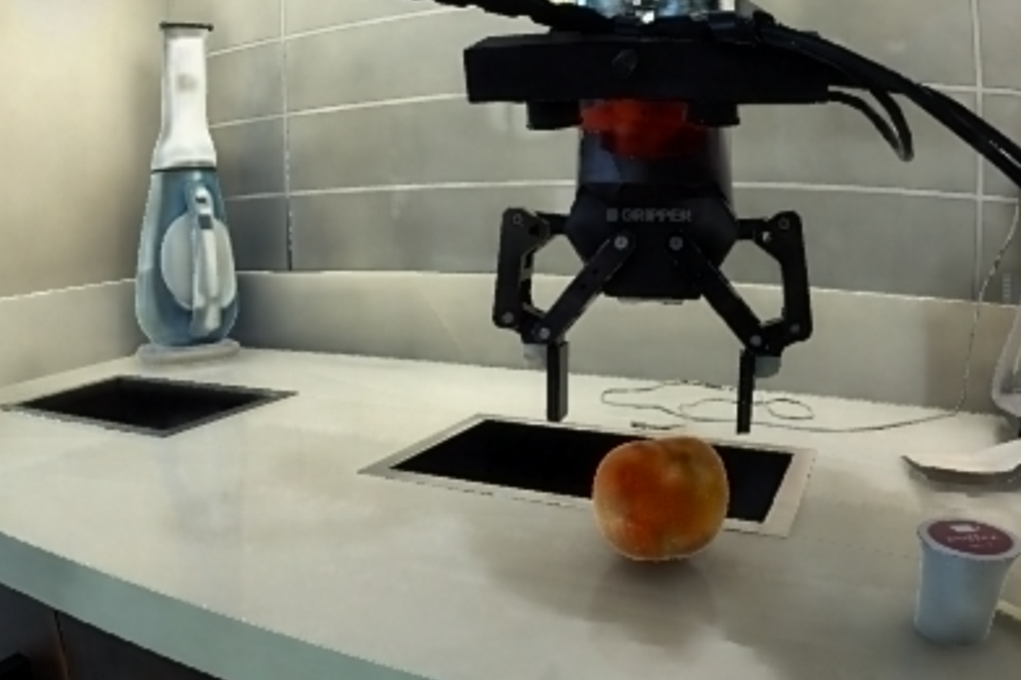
depth of the coffee pod near (957, 548)
In m, please. Leave out the unit. 0.300
How wide is the red yellow apple near (683, 506), so I know how far to open the claw (m)? Leave out the unit. 0.067
Out of the red yellow apple near (683, 506) and the hand vacuum near (194, 248), which one is the farther away? hand vacuum
